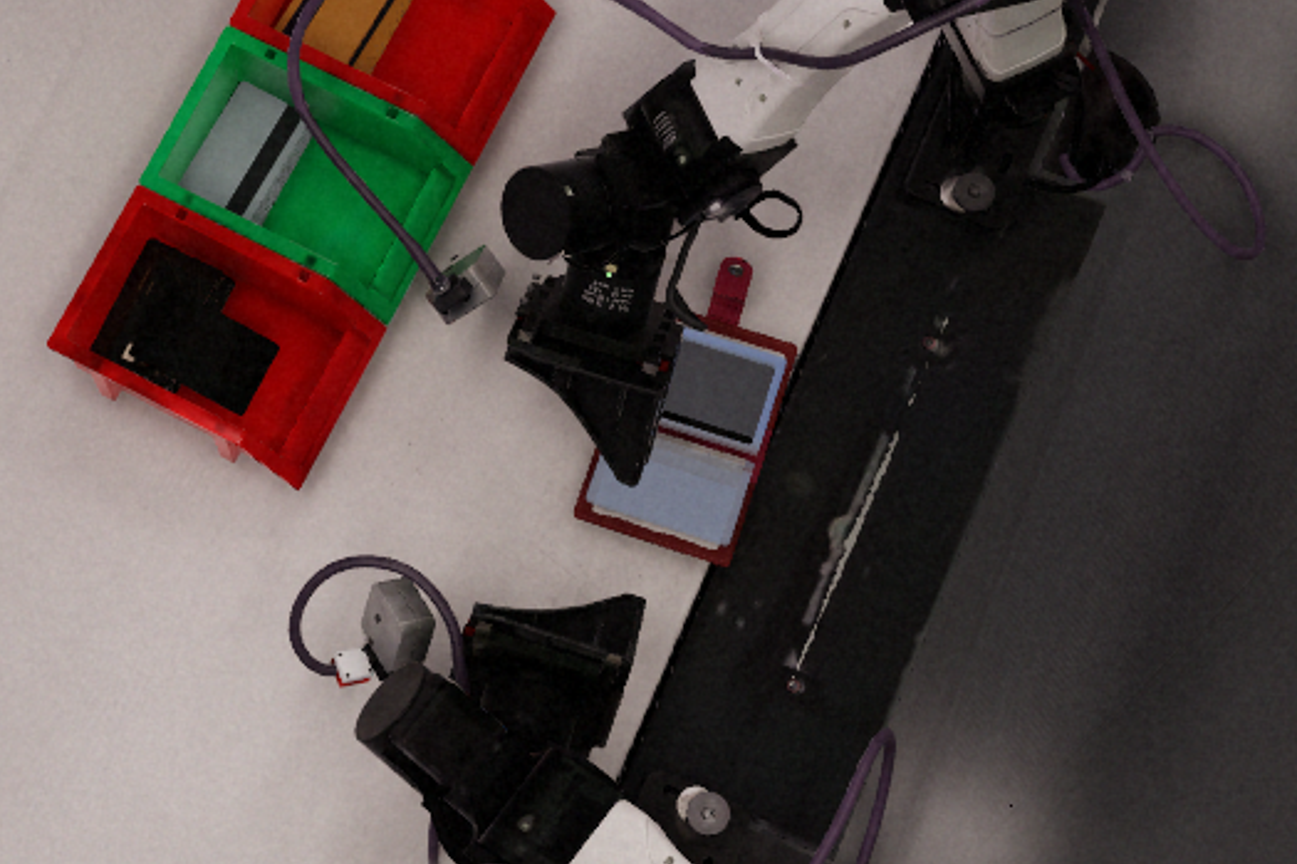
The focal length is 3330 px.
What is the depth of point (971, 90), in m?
2.176
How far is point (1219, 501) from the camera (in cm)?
213.8
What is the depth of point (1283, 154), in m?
2.202
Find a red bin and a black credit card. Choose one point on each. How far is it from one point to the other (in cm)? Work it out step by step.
Red bin: pixel (275, 290), depth ~ 217.2 cm
Black credit card: pixel (124, 325), depth ~ 218.0 cm
Difference across the image ~ 10.2 cm
Depth difference = 218.0 - 217.2 = 0.8 cm
Straight-line distance = sqrt(difference across the image**2 + depth difference**2) = sqrt(10.2**2 + 0.8**2) = 10.2 cm
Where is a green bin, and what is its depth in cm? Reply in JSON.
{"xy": [310, 206], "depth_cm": 221.0}
